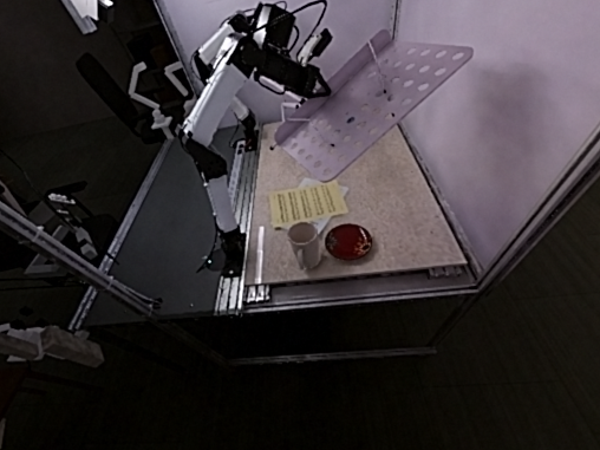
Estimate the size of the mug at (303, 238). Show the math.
Actual size: about 15.4 cm
Edges: (298, 222), (313, 266)
Apparent size = sqrt((313 - 298)^2 + (266 - 222)^2) = 46 px
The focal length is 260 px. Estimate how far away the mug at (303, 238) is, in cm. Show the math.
Distance = focal length * actual size / apparent size = 260 * 15.4 / 46 = 87.0 cm
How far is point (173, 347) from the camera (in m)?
1.615
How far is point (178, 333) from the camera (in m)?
0.969
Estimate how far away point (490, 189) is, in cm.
69.7
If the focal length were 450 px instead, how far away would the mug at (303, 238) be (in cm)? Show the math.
Distance = focal length * actual size / apparent size = 450 * 15.4 / 46 = 150.7 cm
